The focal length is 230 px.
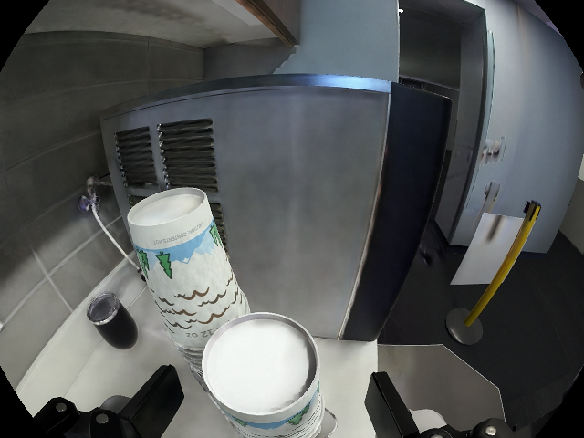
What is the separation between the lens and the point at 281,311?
39.1cm

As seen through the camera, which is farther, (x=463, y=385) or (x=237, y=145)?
(x=463, y=385)

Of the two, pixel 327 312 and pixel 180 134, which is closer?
pixel 180 134

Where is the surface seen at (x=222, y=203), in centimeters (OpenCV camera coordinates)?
(-9.7, -2.1, 30.1)

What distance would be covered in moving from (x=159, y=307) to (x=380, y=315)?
1.128 feet

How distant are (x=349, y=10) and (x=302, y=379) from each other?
82.6 centimetres

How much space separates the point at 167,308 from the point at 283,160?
19.4 centimetres

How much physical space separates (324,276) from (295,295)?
69 millimetres

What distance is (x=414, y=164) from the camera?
0.222 metres

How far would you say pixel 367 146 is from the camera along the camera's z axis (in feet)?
0.742

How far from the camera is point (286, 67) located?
0.602 metres

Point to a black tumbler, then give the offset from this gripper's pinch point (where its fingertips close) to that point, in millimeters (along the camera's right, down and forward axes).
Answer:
[110, 329], offset (-332, 133, 200)

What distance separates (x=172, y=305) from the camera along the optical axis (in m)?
0.136

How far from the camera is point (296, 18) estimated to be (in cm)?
44.9

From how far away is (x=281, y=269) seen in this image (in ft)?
1.106

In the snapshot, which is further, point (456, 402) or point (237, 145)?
point (456, 402)

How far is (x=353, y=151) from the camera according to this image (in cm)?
23.2

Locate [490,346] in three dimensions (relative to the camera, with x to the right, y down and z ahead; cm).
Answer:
(143.9, 92.3, 98.6)
